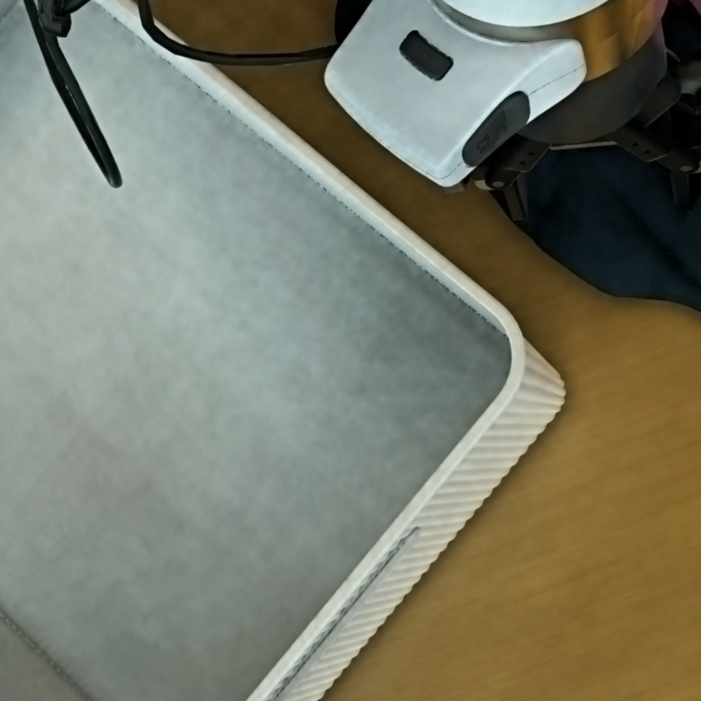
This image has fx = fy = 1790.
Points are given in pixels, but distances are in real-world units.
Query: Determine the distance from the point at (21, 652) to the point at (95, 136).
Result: around 12.0 in
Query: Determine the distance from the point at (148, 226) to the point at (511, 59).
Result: around 13.0 in
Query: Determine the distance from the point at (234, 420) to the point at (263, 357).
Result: around 1.3 in
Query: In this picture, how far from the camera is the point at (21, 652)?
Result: around 34.3 in
